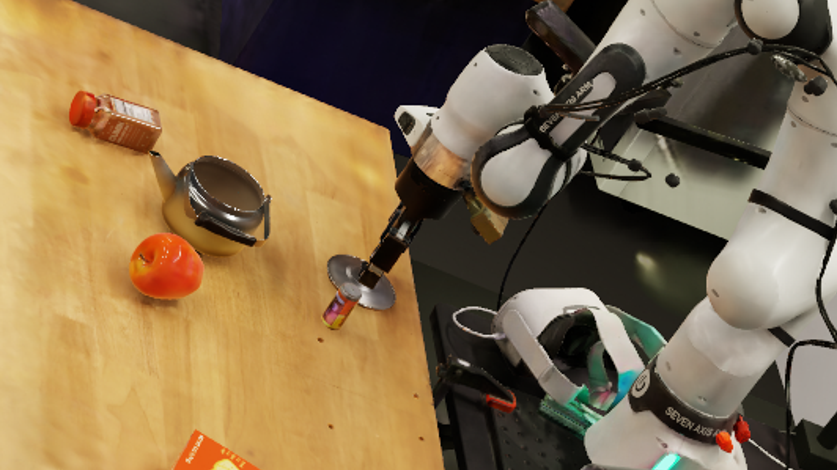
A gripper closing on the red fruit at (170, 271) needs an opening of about 0.09 meters.
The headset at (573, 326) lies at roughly 4.51 meters from the camera.
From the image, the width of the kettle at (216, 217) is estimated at 0.13 meters.
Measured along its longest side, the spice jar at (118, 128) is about 0.09 meters.
